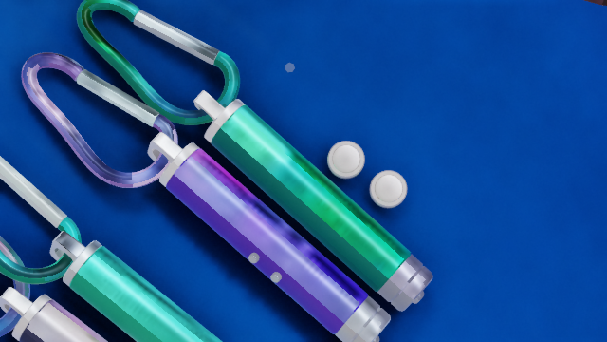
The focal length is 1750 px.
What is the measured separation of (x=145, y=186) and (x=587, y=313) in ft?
0.37

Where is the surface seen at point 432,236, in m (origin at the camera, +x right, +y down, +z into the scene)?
(0.032, 0.016, 0.431)

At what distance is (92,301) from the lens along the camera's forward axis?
0.42 meters

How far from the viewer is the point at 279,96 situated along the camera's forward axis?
435 mm

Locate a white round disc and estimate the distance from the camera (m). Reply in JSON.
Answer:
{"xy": [345, 152], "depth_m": 0.429}

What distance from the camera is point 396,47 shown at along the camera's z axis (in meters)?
0.44

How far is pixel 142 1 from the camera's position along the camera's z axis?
438mm

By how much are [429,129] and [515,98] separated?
0.02 meters

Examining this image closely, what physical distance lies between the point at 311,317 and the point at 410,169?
4.4 centimetres

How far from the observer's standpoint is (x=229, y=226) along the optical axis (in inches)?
16.47

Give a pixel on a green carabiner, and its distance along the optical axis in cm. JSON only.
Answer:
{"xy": [27, 191], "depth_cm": 42.5}

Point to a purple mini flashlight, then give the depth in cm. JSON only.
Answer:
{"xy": [334, 312], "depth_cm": 41.6}

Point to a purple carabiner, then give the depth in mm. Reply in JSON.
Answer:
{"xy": [99, 170], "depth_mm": 425}

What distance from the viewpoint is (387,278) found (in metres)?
0.42

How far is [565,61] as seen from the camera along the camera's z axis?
0.44 metres

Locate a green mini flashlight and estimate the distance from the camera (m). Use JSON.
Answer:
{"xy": [284, 172], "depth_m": 0.419}

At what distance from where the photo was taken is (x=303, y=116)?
1.426ft

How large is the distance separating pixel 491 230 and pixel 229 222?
6.5cm

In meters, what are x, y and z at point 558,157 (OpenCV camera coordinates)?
(0.063, -0.003, 0.434)
